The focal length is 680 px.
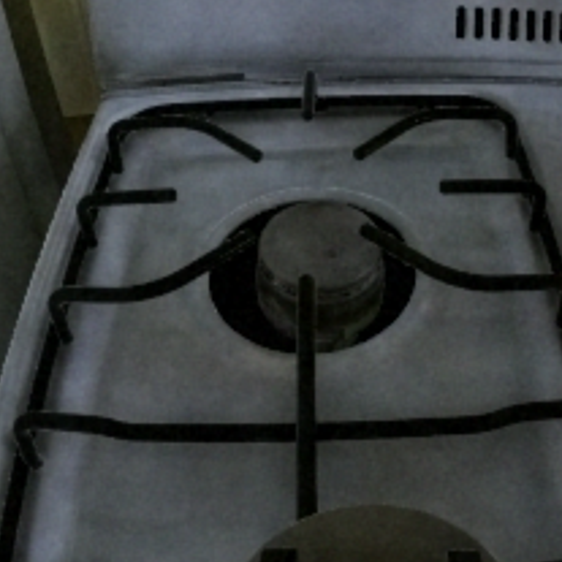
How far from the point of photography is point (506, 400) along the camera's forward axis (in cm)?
27.1

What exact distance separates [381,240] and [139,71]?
0.219 m

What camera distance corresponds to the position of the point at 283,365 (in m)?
0.292

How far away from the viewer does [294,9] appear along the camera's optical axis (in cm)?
37.7

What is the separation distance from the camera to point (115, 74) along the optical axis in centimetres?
40.4

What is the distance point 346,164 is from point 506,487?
209mm

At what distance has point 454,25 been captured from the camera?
0.372 meters

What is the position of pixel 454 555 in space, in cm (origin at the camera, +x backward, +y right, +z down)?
(-12.1, 3.3, 5.4)

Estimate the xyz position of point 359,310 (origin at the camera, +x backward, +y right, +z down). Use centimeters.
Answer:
(-31.8, 3.7, 1.4)

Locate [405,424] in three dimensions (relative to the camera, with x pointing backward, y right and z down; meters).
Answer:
(-0.218, 0.041, 0.048)

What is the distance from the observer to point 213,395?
28.7 cm

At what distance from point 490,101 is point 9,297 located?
0.357 m

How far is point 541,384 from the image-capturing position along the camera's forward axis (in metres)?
0.270

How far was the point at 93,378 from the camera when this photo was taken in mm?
296

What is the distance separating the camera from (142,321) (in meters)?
0.318
